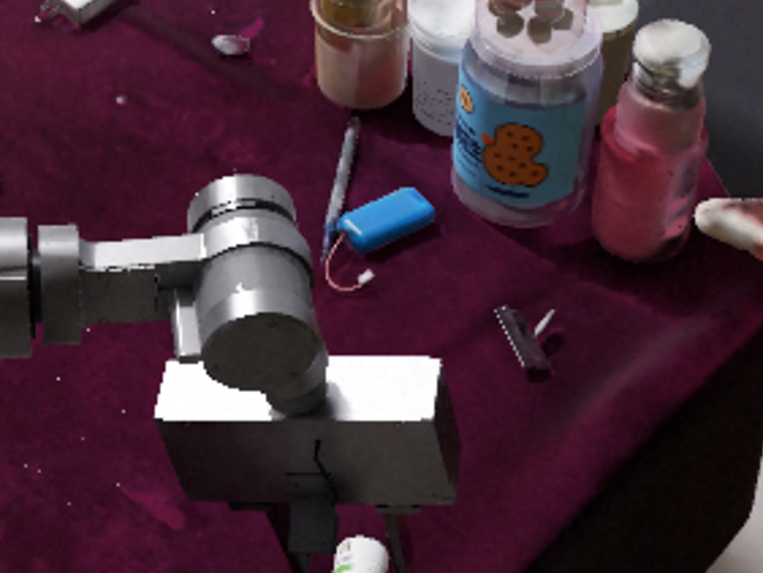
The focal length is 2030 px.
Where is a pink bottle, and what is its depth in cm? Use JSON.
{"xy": [661, 131], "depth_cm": 147.4}
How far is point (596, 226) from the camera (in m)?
1.563
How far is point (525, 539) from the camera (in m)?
1.354
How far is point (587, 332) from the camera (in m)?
1.499
